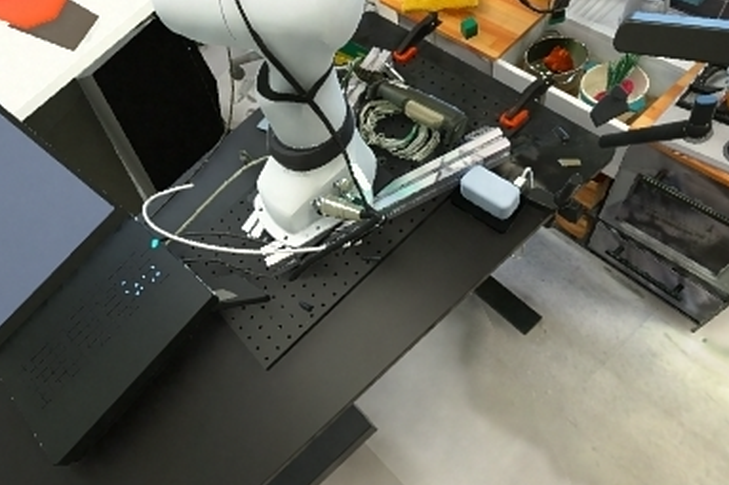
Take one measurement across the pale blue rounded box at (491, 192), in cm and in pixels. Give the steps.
Physical span: about 9.2 cm
Edges: (464, 175), (515, 207)
Span in the image = sqrt((515 - 464)^2 + (207 - 175)^2) = 60 px
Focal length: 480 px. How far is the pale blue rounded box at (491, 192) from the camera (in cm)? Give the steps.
Distance = focal length * physical span / span in the image = 480 * 9.2 / 60 = 73.6 cm
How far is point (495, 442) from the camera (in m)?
1.305
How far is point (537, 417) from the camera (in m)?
1.298
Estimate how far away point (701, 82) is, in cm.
87.4
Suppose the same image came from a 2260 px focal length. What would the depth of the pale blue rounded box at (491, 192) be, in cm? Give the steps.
Distance = focal length * physical span / span in the image = 2260 * 9.2 / 60 = 346.5 cm
